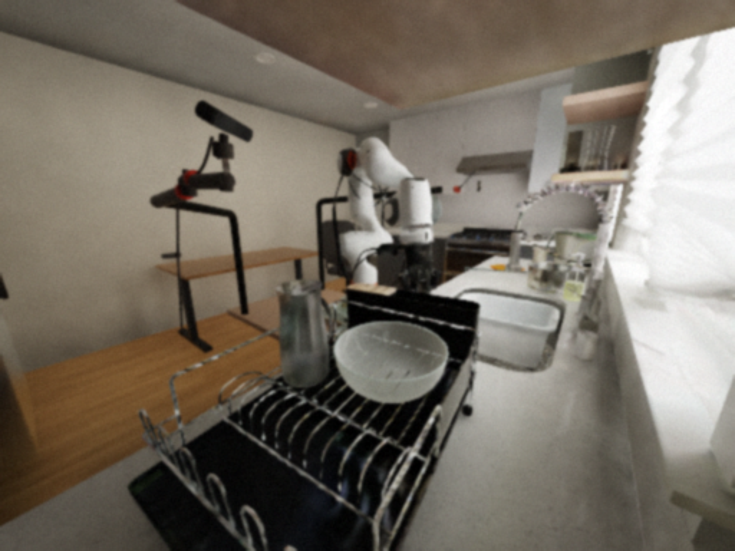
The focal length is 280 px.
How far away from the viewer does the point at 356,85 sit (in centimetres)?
25.0

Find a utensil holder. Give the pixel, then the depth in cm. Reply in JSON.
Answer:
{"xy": [418, 306], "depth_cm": 56.9}

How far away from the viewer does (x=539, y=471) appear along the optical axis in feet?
1.343

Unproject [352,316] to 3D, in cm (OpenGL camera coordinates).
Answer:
(-3.7, -9.9, -66.9)

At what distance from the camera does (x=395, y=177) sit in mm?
928

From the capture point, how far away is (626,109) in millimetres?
1410

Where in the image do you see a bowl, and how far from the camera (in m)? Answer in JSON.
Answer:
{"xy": [365, 356], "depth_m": 0.519}

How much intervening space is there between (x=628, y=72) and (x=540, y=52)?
2056mm

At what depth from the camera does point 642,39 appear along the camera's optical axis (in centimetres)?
18.2

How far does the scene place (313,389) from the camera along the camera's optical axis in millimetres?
498

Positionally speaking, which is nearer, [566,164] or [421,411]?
[421,411]

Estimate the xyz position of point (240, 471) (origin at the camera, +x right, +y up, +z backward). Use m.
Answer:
(-0.164, -0.252, -0.355)

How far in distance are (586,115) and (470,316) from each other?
169.3 cm

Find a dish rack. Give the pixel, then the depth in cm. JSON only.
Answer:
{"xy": [332, 482], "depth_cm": 34.0}

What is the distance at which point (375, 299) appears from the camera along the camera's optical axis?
0.622 metres

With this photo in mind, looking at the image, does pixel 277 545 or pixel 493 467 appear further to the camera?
pixel 493 467

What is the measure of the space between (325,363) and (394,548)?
0.247 meters

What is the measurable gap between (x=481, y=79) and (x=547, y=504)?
1.670 feet

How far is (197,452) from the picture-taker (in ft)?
1.253

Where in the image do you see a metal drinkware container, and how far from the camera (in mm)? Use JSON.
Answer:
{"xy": [303, 365], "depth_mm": 439}

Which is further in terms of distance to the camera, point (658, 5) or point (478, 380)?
point (478, 380)
